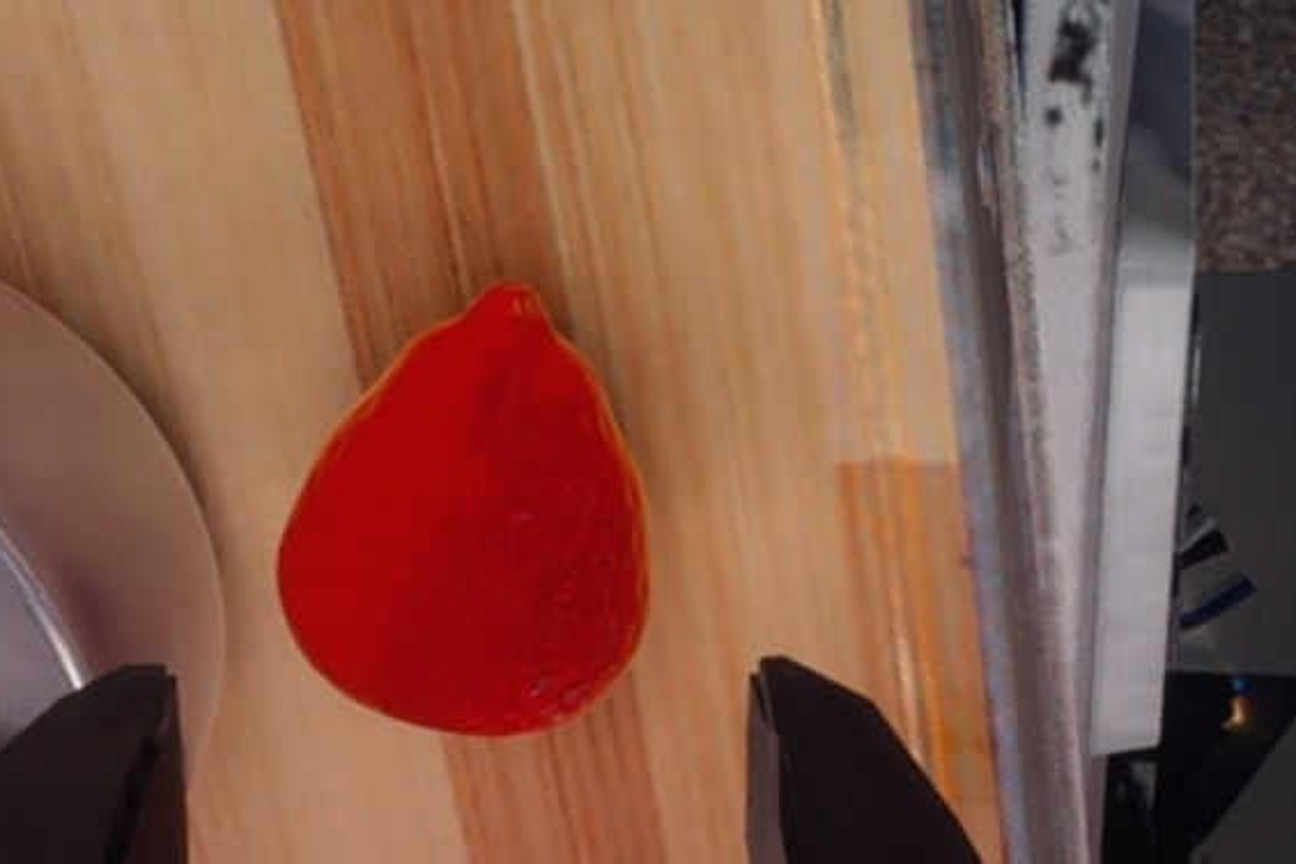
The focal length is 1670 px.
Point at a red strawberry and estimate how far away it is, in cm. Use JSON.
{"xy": [527, 584], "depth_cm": 17.1}
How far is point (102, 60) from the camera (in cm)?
20.9
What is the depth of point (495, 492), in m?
0.171
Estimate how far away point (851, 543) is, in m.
0.195
